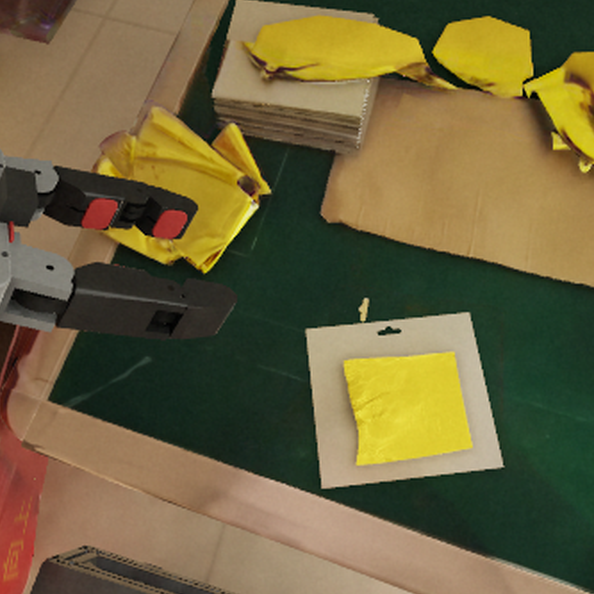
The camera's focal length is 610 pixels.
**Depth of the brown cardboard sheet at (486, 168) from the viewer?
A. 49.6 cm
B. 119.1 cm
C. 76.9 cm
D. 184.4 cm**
C.

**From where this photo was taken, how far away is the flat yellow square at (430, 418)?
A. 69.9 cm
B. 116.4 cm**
A.

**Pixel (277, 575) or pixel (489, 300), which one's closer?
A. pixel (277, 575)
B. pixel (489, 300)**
B.

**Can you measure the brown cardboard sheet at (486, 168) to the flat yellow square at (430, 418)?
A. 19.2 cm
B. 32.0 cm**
B.

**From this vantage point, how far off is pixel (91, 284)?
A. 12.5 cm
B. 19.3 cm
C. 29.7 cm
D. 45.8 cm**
D.

